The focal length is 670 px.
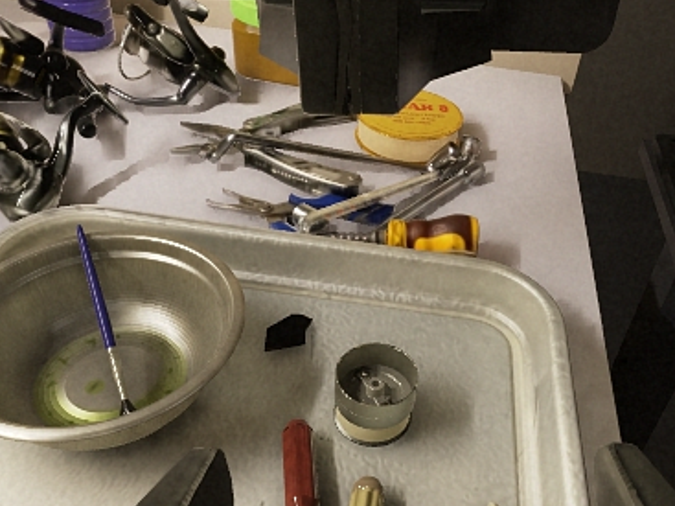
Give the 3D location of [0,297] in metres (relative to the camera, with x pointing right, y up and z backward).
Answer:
(-0.163, -0.022, -0.349)

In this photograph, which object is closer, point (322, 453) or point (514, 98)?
point (322, 453)

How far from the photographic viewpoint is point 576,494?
0.897 feet

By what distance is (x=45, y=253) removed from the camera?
363 millimetres

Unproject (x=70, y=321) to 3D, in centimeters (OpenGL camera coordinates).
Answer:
(-14.1, -3.6, -37.6)

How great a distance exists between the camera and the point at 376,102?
2.53 inches

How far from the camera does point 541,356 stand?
353mm

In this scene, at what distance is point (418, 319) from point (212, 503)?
0.306 meters

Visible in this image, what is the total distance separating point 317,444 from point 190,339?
0.094 m

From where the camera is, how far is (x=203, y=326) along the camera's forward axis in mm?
367

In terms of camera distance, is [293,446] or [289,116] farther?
[289,116]

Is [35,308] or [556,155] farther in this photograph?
[556,155]

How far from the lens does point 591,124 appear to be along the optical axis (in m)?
1.854

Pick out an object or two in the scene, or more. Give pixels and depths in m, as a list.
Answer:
- steel socket wrench (313, 221): 0.430 m
- red handled screwdriver (304, 444): 0.309 m
- reel spool (377, 400): 0.322 m

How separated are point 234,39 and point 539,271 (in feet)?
1.164

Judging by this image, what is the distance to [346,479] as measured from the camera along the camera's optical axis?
311mm

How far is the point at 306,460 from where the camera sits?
302 millimetres

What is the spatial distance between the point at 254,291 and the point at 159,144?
191 mm
